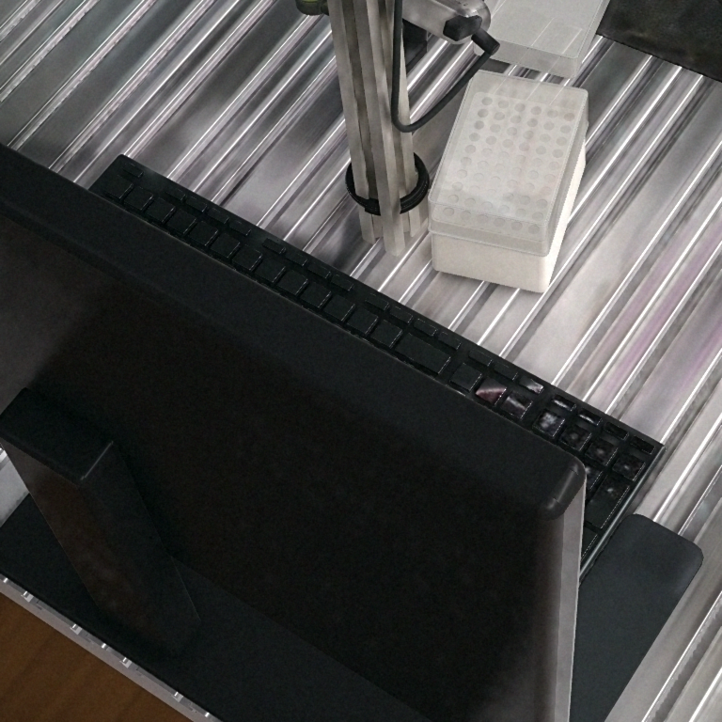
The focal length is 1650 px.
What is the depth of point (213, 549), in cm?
83.9
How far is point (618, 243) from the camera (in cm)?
112.4
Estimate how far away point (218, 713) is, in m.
0.971
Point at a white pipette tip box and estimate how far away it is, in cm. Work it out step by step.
Position in the image: (525, 201)
Opposite edges: (476, 279), (537, 80)
Span in pixels = √((537 - 476)² + (279 - 80)²) = 208 px
True span ≈ 13.8 cm
Distance from the camera = focal length · true span / span in pixels = 1650 · 13.8 / 208 = 109.5 cm
